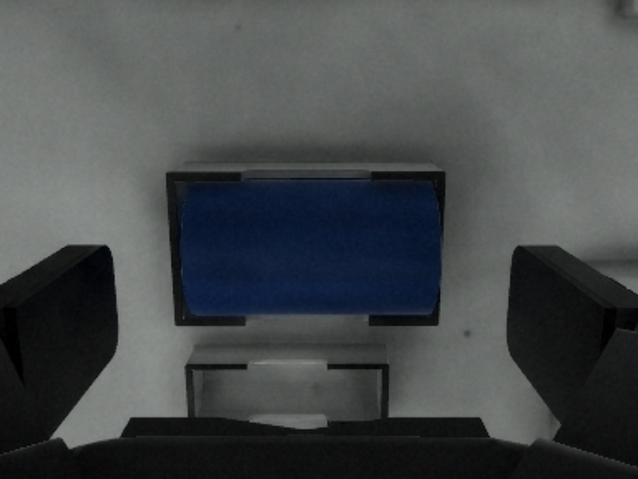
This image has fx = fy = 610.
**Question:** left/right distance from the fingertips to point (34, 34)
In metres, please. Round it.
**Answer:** 0.07 metres left

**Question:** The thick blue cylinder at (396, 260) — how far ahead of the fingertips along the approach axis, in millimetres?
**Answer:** 16 millimetres

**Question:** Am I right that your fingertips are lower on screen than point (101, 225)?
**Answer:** yes

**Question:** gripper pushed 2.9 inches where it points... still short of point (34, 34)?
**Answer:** no

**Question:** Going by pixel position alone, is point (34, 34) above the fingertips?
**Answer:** yes

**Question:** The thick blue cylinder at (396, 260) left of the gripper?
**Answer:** no

